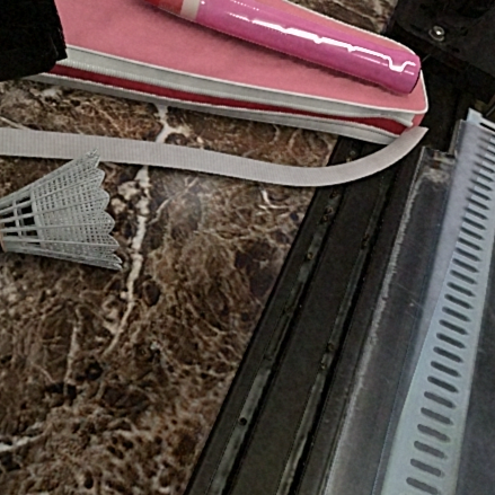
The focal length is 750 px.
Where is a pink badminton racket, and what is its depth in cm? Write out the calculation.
Location: (374, 64)
Edge pixels: (277, 50), (289, 13)
Size in the image = sqrt((289 - 277)^2 + (50 - 13)^2) = 39 px
Physical size: about 2.5 cm
Depth = focal length * physical size / size in the image = 750 * 2.5 / 39 = 48.1 cm
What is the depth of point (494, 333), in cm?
46.9
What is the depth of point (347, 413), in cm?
39.2
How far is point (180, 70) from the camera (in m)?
0.464
